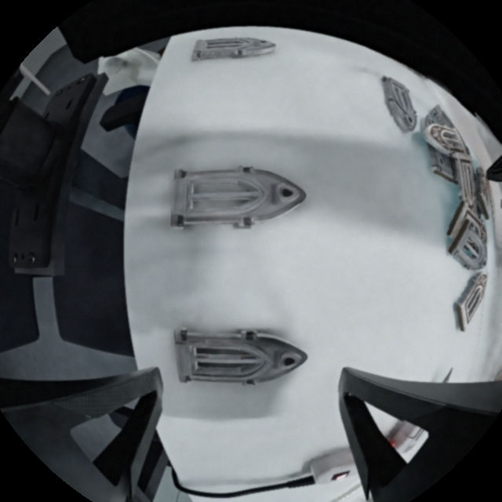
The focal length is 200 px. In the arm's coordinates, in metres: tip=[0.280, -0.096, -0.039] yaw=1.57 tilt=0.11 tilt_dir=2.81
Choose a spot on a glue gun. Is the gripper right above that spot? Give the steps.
Glue gun: pixel (332, 467)
Spot straight below the gripper: (247, 359)
Error right in the picture: about 0.068 m
Error up in the picture: about -0.117 m
Picture right, in the arm's axes = (cos(yaw), sin(yaw)) = (cos(1.57), sin(1.57)) = (0.001, 1.000)
Picture up, in the arm's axes = (-sin(yaw), cos(yaw)) = (-1.000, 0.001)
Move = error right * picture right + error up * picture up = 0.068 * (0.001, 1.000) + (-0.117) * (-1.000, 0.001) = (0.117, 0.068) m
Goal = tip + move = (0.280, -0.096) + (0.117, 0.068) = (0.397, -0.028) m
Distance to move = sqrt(0.117^2 + 0.068^2) = 0.135 m
Lined up (within 0.02 m)? 0.135 >= 0.02, so no
